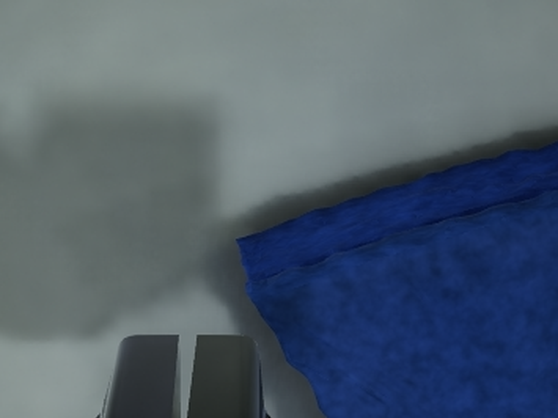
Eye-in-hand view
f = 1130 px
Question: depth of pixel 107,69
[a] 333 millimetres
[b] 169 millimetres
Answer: b

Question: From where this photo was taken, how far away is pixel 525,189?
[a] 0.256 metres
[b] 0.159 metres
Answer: b

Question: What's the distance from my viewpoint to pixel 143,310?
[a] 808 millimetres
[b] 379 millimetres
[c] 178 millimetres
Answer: c

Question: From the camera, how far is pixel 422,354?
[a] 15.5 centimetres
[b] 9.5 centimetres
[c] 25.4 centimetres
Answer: a

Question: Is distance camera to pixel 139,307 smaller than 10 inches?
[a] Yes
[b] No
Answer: a

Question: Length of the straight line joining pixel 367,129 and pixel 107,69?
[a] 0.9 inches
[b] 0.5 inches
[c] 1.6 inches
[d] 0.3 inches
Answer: c

